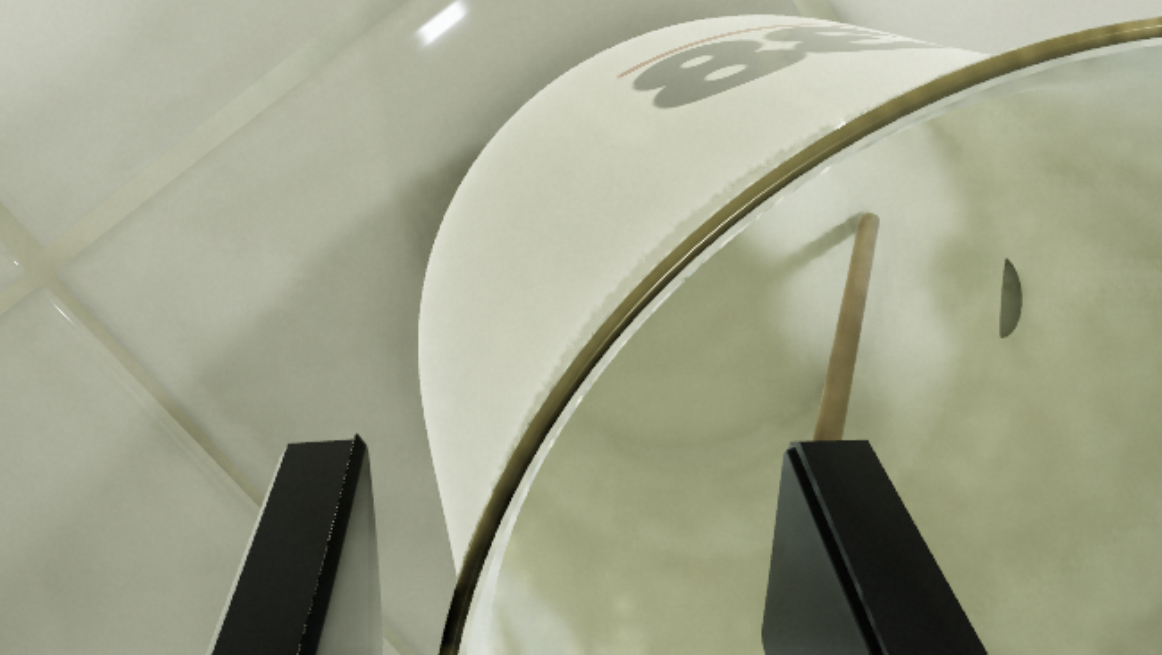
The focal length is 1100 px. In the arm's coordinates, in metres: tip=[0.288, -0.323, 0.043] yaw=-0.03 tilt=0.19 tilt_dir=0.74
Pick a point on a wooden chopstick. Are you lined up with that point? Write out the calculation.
Wooden chopstick: pixel (839, 358)
Spot straight below the gripper: (482, 293)
Error right in the image ≈ 0.041 m
Error up in the image ≈ -0.002 m
Image right, in the arm's axes = (cos(yaw), sin(yaw)) = (cos(-0.03), sin(-0.03)) = (1.000, -0.030)
Image up, in the arm's axes = (-sin(yaw), cos(yaw)) = (0.030, 1.000)
Move = error right × image right + error up × image up = 0.041 × (1.000, -0.030) + (-0.002) × (0.030, 1.000) = (0.041, -0.003) m
Target = tip + move = (0.288, -0.323) + (0.041, -0.003) = (0.329, -0.326) m
Length of the move = √(0.041² + (-0.003)²) = 0.041 m
Lined up (within 0.02 m)? 0.041 ≥ 0.02, so no
